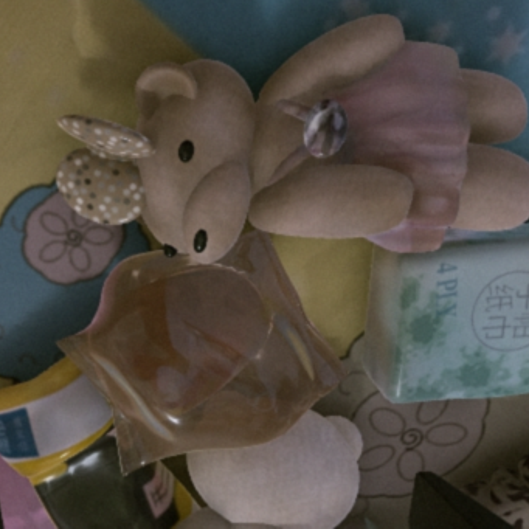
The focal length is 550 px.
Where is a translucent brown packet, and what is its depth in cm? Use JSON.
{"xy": [186, 373], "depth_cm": 12.9}
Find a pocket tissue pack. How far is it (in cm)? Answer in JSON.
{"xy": [517, 304], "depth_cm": 16.3}
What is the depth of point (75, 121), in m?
0.130
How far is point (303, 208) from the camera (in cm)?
13.8
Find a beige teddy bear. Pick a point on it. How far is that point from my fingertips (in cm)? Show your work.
Where the fingertips would meet: at (210, 504), depth ≈ 10.4 cm
Beige teddy bear: at (356, 100), depth ≈ 14.1 cm
Ahead = object depth - fingertip depth = 14.1 - 10.4 = 3.7 cm
Right of the fingertips ≈ 3.6 cm
Down from the fingertips ≈ -8.7 cm
Straight-line distance = √(ahead² + right² + down²) = √(3.7² + 3.6² + (-8.7)²) = 10.1 cm
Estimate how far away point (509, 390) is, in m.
0.174
